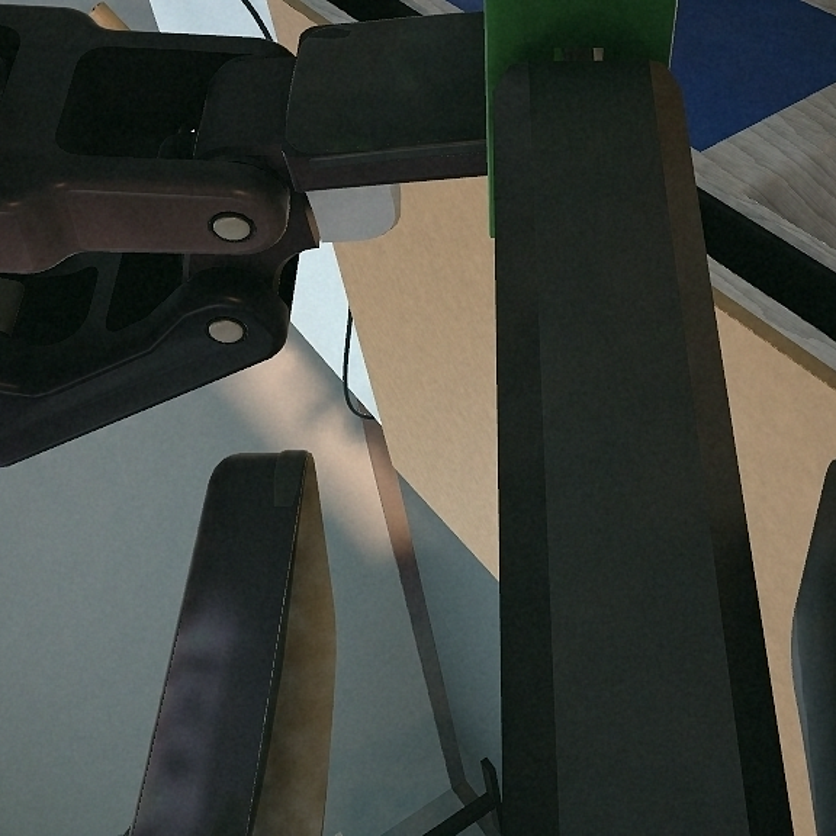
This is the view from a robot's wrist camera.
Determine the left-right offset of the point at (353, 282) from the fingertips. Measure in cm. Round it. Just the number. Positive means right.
-6
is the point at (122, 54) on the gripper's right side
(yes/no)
No
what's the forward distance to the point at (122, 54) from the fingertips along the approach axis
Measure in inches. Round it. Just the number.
3
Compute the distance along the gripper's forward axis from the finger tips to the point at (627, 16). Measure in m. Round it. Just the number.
0.04
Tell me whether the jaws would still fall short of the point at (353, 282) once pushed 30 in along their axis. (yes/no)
No
